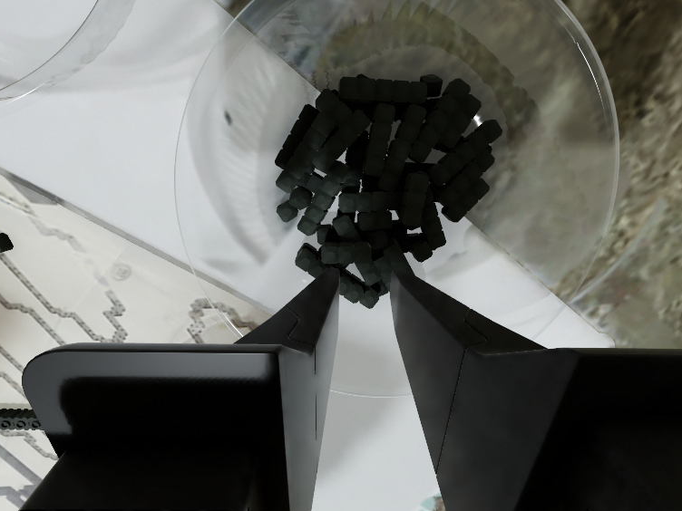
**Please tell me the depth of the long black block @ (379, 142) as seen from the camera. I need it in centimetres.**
14.1 cm.

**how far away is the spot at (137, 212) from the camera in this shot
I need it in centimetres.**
15.6 cm.

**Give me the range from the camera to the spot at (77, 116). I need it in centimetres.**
14.2 cm.

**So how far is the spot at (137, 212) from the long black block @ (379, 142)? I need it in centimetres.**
12.1 cm.

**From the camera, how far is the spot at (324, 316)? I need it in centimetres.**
7.0 cm.

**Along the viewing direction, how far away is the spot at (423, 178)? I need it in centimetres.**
14.0 cm.

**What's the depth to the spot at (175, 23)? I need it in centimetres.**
13.6 cm.

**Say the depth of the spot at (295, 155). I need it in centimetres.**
14.0 cm.

